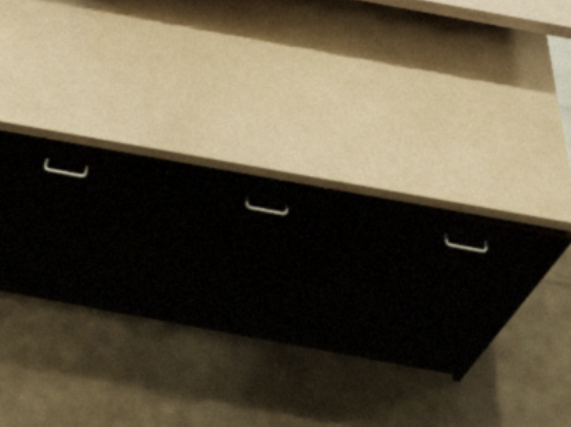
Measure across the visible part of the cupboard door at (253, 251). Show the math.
Actual size ≈ 47.8 cm
Endpoints: (155, 234), (337, 267)
Size in the image = √((337 − 155)² + (267 − 234)²) = 185 px
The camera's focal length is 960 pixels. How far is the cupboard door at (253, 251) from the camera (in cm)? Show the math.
Depth = focal length × actual size ÷ size in the image = 960 × 47.8 ÷ 185 = 248.0 cm
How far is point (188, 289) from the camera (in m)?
2.658
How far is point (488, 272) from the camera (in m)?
2.409
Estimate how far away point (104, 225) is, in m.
2.474
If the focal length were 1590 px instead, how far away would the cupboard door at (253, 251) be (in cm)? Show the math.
Depth = focal length × actual size ÷ size in the image = 1590 × 47.8 ÷ 185 = 410.8 cm
